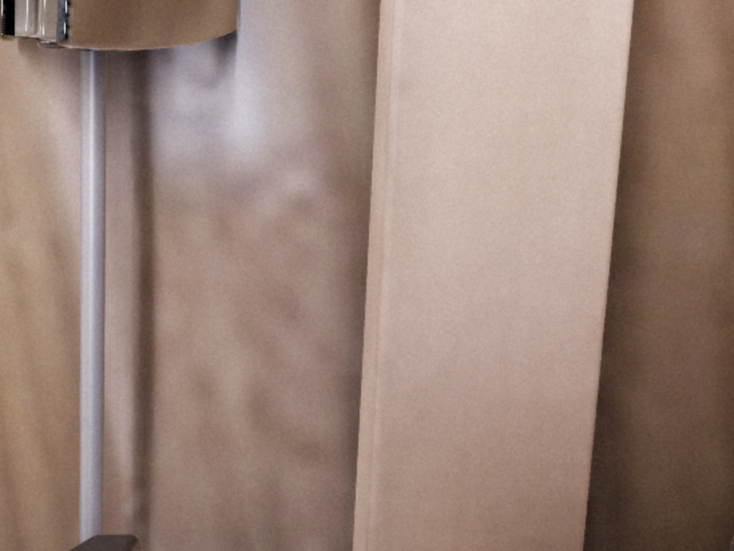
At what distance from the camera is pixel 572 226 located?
0.138 m

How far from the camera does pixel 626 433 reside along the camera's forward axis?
16.3 centimetres

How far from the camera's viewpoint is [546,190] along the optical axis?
0.137 meters

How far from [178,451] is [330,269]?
0.033 meters

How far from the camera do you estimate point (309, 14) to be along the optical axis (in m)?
0.151

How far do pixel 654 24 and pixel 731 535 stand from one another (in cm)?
7.3

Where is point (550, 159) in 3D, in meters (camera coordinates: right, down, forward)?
(0.021, -0.013, 0.136)

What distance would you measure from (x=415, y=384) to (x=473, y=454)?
0.47 inches

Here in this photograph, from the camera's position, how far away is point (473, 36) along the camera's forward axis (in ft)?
0.432

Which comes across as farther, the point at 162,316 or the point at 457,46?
the point at 162,316

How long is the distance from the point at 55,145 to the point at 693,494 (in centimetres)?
10.0

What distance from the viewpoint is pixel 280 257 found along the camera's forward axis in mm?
157

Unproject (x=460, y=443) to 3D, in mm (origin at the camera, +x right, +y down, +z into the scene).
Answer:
(11, 20, 142)

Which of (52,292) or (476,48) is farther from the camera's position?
(52,292)

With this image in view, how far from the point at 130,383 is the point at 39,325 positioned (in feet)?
0.048

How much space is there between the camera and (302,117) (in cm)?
15.3

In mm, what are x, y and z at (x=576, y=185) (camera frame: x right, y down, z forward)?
(25, -11, 137)

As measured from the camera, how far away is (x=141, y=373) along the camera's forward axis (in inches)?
6.28

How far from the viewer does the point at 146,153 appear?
15.4 centimetres

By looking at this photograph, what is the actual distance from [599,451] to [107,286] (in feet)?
0.235
